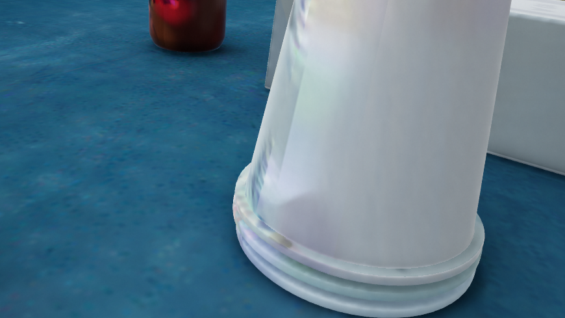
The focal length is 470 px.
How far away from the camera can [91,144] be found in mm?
190

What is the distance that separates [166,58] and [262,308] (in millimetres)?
223

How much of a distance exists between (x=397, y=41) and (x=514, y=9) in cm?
13.4

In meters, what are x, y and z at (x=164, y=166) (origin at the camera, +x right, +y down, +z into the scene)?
(-0.045, 0.003, 0.180)

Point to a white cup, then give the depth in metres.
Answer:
(317, 191), 0.116 metres

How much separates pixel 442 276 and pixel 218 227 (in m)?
0.067

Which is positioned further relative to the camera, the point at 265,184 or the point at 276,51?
the point at 276,51

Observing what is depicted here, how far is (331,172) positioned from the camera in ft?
0.372

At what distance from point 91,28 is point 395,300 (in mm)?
322

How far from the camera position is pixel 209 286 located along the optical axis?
0.126m

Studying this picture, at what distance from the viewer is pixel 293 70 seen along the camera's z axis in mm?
115

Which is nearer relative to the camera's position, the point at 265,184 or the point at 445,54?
the point at 445,54

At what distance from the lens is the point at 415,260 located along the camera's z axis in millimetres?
119

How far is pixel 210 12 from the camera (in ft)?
1.013

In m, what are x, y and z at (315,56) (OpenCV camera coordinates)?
(0.008, -0.024, 0.109)

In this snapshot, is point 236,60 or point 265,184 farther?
point 236,60

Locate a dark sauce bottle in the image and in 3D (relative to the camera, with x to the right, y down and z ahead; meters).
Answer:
[193,13], at (-0.058, -0.095, 0.303)

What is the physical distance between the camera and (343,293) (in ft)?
0.394

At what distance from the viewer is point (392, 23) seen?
0.324 ft
